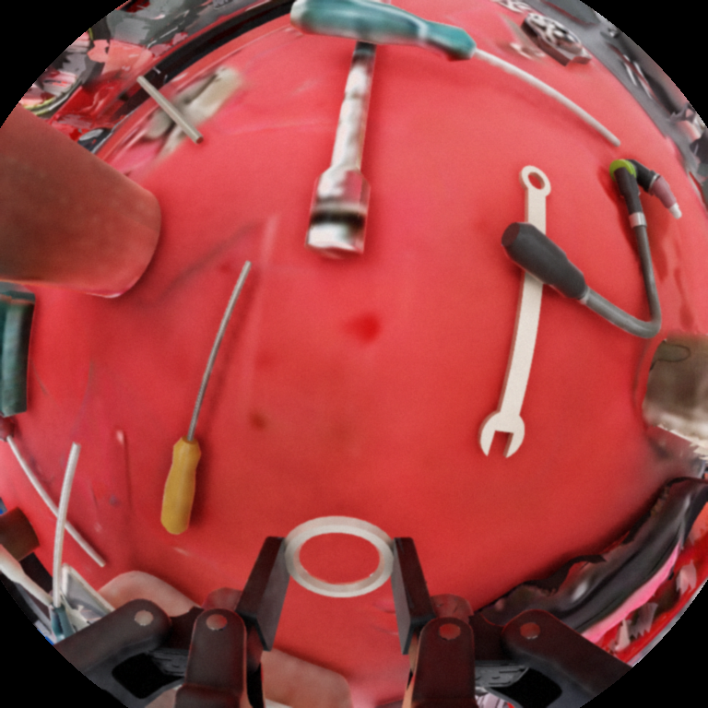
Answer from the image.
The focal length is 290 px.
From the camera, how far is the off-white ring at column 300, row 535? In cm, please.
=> 8.0
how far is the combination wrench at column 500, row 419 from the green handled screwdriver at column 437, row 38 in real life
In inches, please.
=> 7.8
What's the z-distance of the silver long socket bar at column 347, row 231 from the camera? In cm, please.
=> 9.6
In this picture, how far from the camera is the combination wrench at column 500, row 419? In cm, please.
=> 11.8
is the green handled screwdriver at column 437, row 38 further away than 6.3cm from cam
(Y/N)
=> Y.
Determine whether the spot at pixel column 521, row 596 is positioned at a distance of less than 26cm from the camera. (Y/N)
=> Y.
